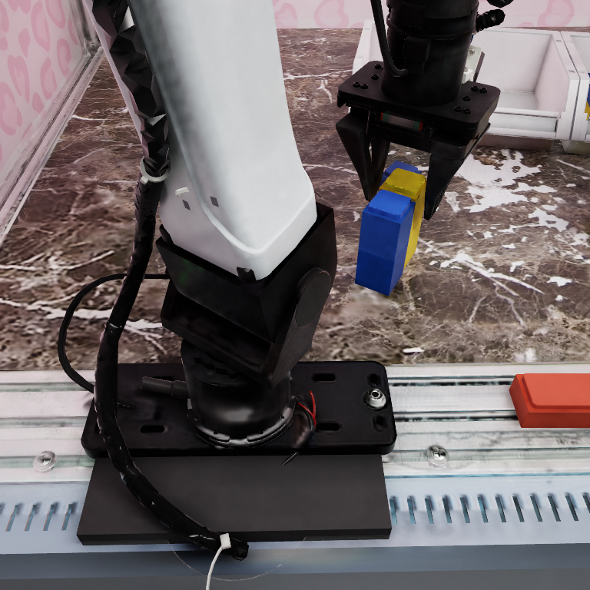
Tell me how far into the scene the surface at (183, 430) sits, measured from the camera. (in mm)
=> 362 mm
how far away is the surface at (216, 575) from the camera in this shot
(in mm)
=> 359 mm
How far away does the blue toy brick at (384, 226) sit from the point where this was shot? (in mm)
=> 433 mm
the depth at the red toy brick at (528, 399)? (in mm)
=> 380 mm
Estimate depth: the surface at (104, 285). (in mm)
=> 488 mm
